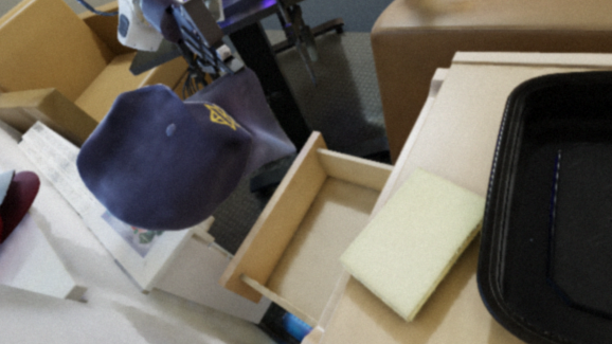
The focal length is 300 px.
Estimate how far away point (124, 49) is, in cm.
170.5
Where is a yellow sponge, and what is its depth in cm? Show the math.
Pixel: (385, 259)
Opposite edges: (372, 293), (458, 186)
Span in the image = sqrt((458 - 372)**2 + (293 - 186)**2) = 137 px
True span ~ 11.4 cm
Distance = focal length * true span / span in the image = 300 * 11.4 / 137 = 25.0 cm
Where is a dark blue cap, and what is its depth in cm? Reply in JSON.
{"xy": [176, 187], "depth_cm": 30.4}
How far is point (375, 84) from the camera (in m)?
1.43
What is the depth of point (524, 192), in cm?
24.6
